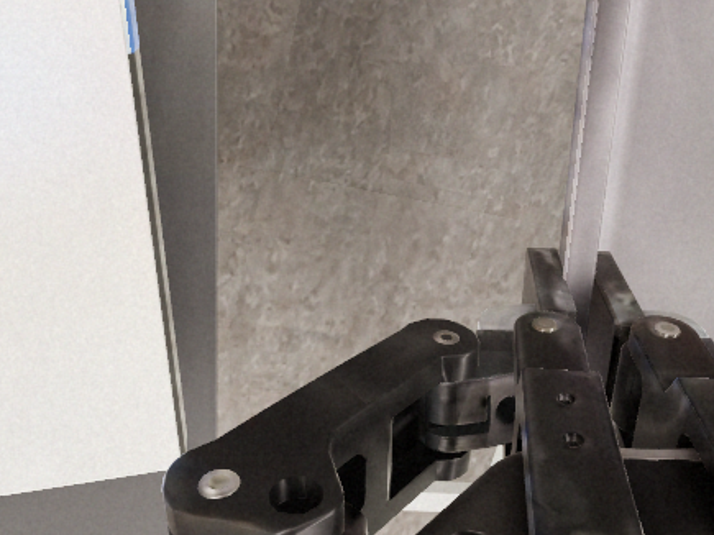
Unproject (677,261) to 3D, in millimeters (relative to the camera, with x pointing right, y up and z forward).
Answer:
(86, 1, 180)

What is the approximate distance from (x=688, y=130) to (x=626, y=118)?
0.018 m

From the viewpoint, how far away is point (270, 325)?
139.9 cm

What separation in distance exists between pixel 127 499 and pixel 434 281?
3.054 ft

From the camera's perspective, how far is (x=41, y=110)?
0.342 metres

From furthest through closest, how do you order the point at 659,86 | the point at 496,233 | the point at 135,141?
the point at 496,233
the point at 135,141
the point at 659,86

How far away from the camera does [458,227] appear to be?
139.9cm

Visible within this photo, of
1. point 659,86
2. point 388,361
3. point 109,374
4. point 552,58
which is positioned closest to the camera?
point 388,361

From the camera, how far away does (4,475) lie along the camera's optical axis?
41.1 centimetres

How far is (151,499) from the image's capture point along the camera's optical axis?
0.589m

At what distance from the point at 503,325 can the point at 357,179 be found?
1.198 m

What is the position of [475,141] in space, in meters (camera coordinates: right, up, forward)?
(0.231, 0.245, 1.336)

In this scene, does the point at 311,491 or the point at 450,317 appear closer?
the point at 311,491

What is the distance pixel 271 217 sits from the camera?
4.315 feet

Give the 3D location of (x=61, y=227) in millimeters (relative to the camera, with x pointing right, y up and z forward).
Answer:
(-147, 20, 364)

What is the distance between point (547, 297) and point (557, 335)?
0.061 ft

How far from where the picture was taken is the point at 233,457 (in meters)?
0.094

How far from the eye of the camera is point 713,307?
0.619 feet

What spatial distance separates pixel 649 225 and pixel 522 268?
1.322m

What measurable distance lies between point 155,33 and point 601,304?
0.395 meters

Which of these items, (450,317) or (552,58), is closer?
(552,58)

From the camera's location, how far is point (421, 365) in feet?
0.370

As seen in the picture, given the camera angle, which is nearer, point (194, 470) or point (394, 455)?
point (194, 470)
